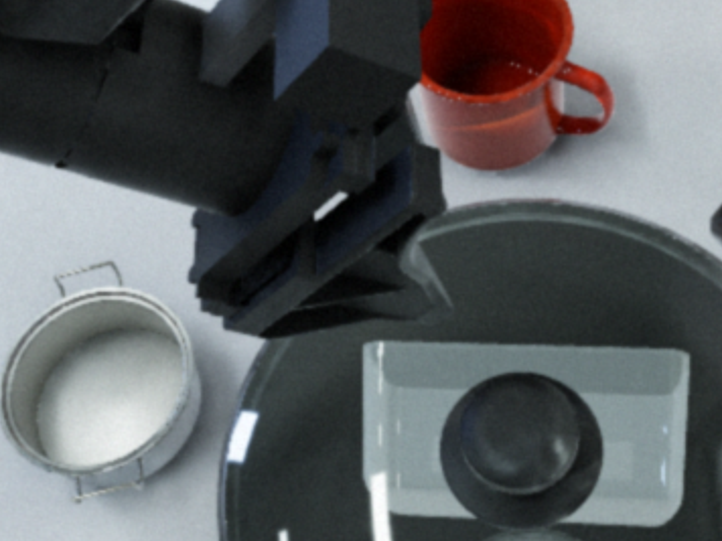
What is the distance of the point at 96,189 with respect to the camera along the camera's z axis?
2.414ft

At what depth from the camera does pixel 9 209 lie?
738 mm

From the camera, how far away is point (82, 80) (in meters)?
0.331

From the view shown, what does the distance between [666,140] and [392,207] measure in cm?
38.6

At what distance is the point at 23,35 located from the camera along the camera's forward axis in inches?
11.72

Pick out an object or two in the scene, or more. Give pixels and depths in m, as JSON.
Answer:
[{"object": "red mug", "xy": [489, 69], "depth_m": 0.731}, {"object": "low steel pot", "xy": [128, 363], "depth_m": 0.680}]

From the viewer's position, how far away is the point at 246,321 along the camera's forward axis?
1.317 feet

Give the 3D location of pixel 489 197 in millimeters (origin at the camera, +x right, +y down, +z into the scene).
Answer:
(71, -40, 694)

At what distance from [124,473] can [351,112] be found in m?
0.381

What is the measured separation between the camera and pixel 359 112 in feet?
0.982

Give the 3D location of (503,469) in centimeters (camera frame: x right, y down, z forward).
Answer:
(5.1, 7.1, 45.9)

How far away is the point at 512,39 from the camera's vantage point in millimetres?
712

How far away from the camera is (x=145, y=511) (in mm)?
643

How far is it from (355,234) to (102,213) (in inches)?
15.53
